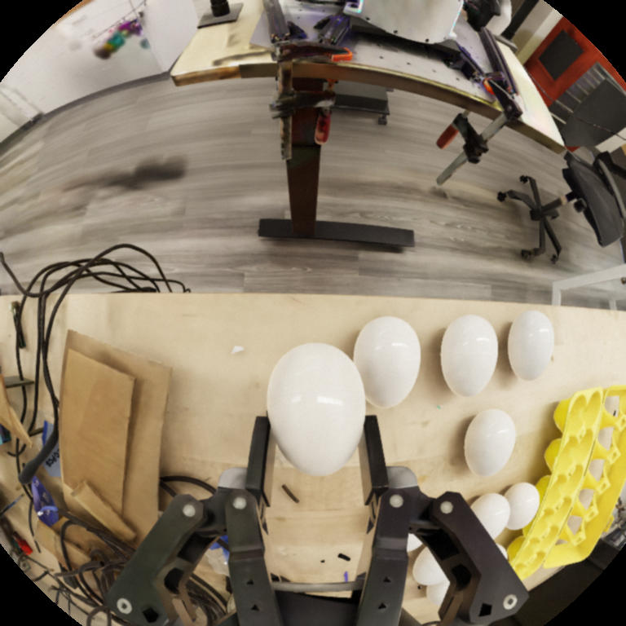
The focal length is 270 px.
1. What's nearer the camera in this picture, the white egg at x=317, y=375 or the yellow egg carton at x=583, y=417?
The white egg
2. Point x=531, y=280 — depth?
1204 mm
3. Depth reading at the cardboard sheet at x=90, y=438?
145 mm
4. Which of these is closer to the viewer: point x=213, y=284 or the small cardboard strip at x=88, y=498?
The small cardboard strip at x=88, y=498
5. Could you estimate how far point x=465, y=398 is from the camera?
197 mm
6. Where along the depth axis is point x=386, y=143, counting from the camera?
1216 mm
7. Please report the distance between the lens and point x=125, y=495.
151 mm
